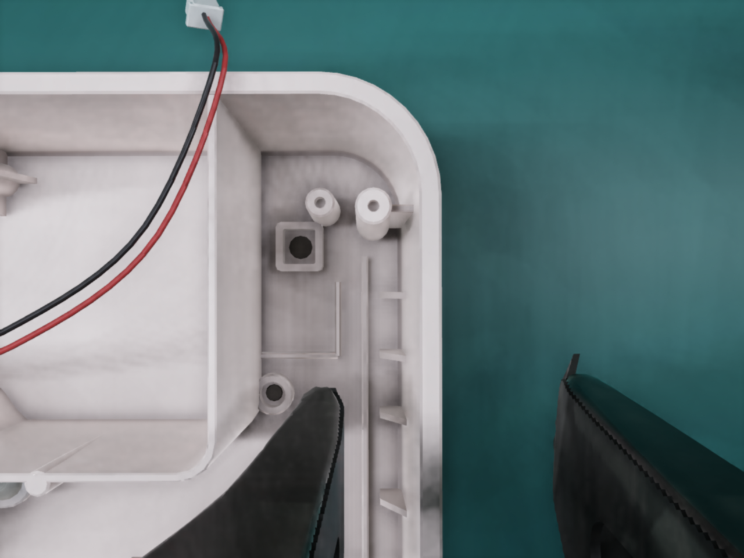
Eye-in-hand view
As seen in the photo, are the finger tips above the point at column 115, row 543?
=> yes
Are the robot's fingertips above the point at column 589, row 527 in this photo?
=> yes
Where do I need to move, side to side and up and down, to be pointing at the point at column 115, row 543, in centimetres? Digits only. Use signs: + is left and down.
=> [5.0, 3.4]
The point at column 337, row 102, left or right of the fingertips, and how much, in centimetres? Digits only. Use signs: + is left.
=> 1.4
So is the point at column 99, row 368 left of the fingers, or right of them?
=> left
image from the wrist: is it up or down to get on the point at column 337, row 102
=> up
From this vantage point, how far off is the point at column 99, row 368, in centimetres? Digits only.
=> 13.2
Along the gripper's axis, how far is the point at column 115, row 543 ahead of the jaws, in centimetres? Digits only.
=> 1.2
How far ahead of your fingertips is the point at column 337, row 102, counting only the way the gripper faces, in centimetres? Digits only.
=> 1.4
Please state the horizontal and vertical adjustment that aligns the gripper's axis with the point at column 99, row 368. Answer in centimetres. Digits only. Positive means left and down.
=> [5.3, 1.0]
